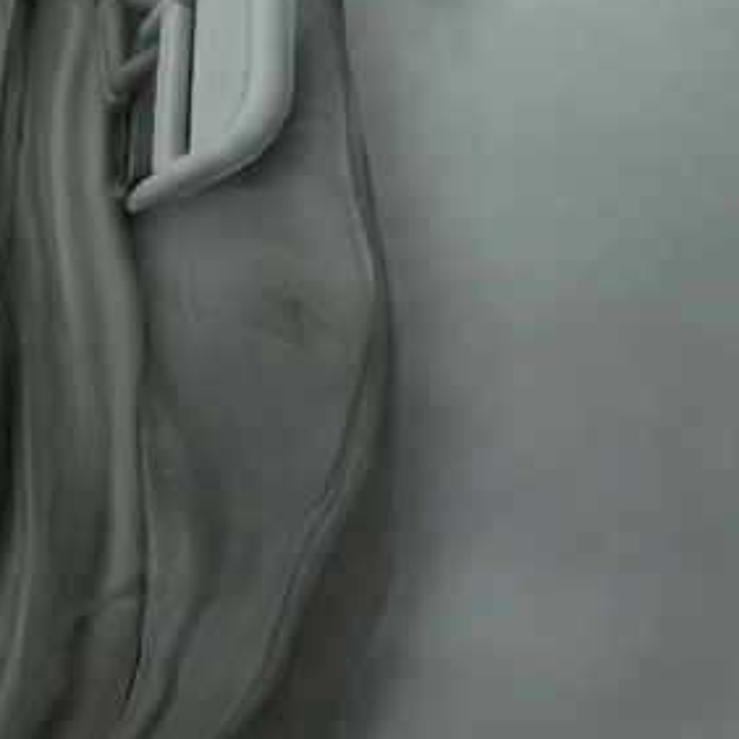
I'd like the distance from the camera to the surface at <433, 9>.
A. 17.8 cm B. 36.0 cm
A
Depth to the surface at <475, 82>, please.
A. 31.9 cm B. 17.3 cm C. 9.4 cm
B
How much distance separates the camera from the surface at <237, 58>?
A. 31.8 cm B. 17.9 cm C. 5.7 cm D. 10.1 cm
D
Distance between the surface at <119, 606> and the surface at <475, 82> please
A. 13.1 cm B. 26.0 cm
A
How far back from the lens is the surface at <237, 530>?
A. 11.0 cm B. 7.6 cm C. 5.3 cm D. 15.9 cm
A
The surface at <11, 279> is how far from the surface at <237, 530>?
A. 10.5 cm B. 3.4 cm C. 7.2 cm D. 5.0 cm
D
